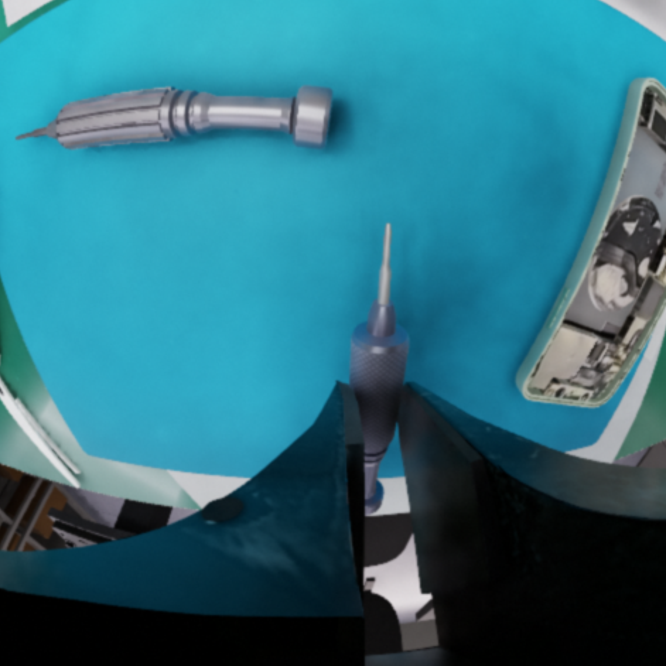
Query: From where the camera sits, does the grey screwdriver at 108,115 lie nearer than point 465,385?
[A] Yes [B] No
Result: [A]
Query: Depth comparison between the opened phone at 586,349 and the purple-grey screwdriver at 374,359: which is farther?
[A] the opened phone [B] the purple-grey screwdriver
Result: [A]
Query: How far is point 434,308 from where the picture was taken?
[A] 11.5 cm [B] 20.9 cm
Result: [A]
Query: How much further from the lens than point 160,324 is point 123,515?
[A] 5.1 cm [B] 9.4 cm [C] 17.4 cm [D] 2.8 cm
Result: [C]
Query: How far do you reckon the purple-grey screwdriver at 374,359 is from the grey screwdriver at 108,115?
[A] 10.0 cm [B] 19.5 cm
Result: [A]
Query: Give me the depth of point 171,316.
[A] 49.6 cm [B] 23.9 cm [C] 11.5 cm [D] 103.2 cm
Result: [C]
